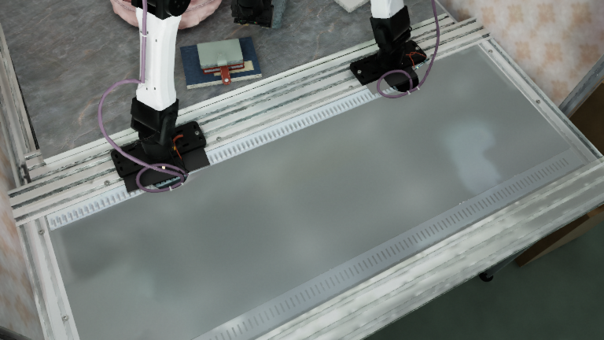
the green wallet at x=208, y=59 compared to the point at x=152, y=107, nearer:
point at x=152, y=107
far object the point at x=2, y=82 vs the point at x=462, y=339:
point at x=462, y=339
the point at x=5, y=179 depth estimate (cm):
101.6
